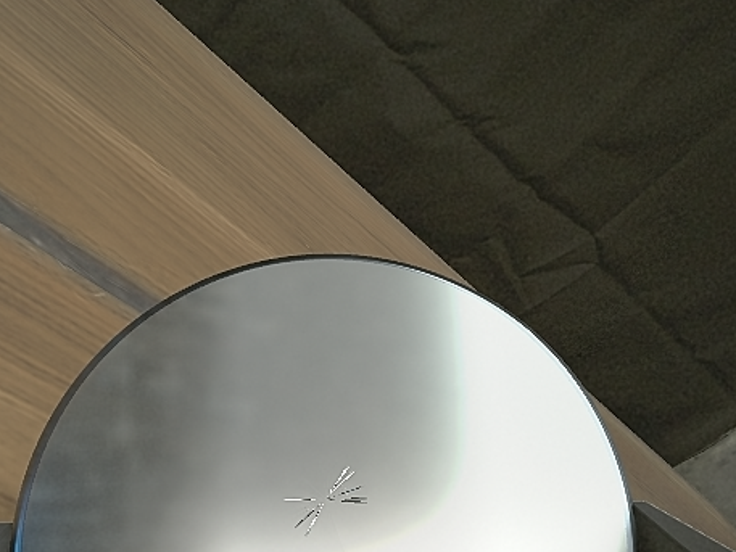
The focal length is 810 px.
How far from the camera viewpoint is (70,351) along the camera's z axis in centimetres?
27.5

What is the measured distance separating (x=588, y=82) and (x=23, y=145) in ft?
1.704

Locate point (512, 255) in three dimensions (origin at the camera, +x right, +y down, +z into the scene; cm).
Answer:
(13.8, -2.0, 78.0)

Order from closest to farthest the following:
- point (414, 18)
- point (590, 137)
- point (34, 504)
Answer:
point (34, 504) < point (414, 18) < point (590, 137)

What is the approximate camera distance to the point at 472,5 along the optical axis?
0.643m

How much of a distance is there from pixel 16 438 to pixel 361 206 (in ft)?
1.237

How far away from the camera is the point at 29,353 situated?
260 mm

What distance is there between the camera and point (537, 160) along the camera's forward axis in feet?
2.395

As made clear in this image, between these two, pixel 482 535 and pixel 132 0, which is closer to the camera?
pixel 482 535

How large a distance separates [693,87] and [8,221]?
0.626 metres

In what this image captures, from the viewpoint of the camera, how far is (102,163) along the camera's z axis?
357 millimetres

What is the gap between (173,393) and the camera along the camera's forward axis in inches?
4.52

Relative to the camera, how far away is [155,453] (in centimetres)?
10.9

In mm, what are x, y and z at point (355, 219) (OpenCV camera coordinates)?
(-9, -39, 561)

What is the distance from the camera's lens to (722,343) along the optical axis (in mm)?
909

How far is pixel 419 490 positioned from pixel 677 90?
0.702 meters

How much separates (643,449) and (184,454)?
77.7 centimetres

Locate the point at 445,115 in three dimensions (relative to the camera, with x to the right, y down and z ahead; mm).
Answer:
(64, -135, 683)

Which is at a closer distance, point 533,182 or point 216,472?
point 216,472

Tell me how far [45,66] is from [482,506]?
0.331 meters

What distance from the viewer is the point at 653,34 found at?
2.294ft

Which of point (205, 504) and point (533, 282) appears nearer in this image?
point (205, 504)

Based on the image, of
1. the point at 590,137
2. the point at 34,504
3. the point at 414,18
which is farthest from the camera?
the point at 590,137
